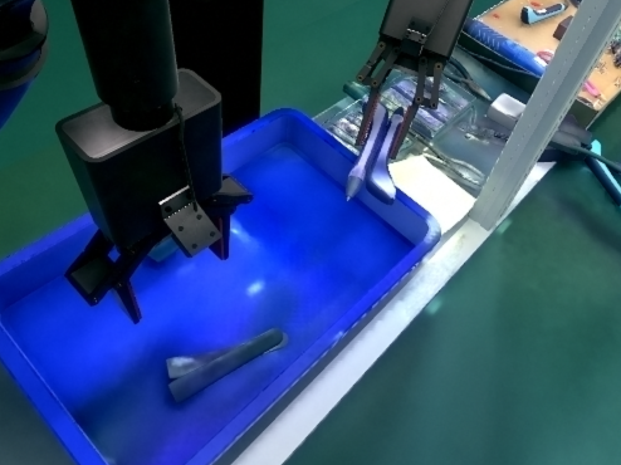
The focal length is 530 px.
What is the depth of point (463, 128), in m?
0.896
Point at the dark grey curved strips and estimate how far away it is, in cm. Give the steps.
Location: (225, 362)
Edges: (172, 394), (281, 332)
Size in pixels = sqrt((281 - 172)^2 + (394 - 332)^2) = 125 px
Physical size: about 12.6 cm
Depth = focal length * physical size / size in pixels = 530 * 12.6 / 125 = 53.4 cm
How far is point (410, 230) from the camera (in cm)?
70.8
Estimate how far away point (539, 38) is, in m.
1.125
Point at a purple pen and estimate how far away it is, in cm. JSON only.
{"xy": [376, 185], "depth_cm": 62.5}
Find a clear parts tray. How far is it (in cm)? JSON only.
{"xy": [425, 132], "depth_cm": 86.1}
